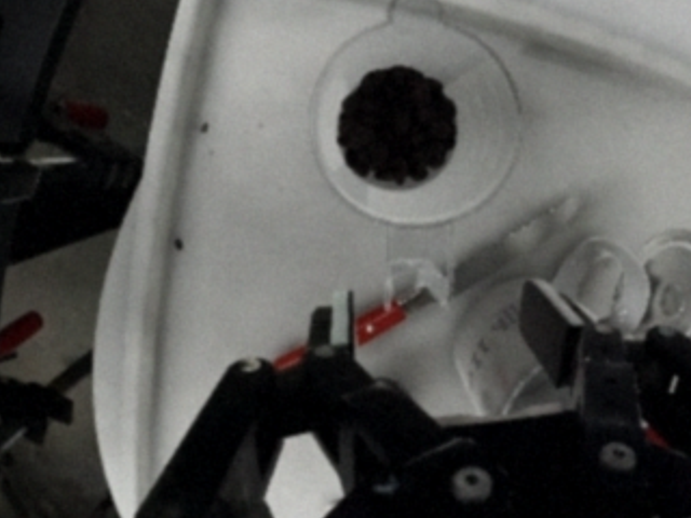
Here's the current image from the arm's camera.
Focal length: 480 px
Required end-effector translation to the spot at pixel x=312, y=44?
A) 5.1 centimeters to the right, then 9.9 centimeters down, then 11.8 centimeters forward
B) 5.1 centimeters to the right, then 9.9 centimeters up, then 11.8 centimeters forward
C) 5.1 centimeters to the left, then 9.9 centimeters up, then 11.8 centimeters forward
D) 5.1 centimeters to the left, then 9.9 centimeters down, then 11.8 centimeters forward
C

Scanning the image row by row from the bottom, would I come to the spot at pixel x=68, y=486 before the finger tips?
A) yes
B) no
A

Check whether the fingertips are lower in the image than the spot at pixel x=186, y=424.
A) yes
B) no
B

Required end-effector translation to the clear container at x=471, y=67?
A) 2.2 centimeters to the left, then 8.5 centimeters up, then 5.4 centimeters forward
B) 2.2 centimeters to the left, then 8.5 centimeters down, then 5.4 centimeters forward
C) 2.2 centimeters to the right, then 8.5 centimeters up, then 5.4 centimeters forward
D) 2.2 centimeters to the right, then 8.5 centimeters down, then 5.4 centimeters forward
C

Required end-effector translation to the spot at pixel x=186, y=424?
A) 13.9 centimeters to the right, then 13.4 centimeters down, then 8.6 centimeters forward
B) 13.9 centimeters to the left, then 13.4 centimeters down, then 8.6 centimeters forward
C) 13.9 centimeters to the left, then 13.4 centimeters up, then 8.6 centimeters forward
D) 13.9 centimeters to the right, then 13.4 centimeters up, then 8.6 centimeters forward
B

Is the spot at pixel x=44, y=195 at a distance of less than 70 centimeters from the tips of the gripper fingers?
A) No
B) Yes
B

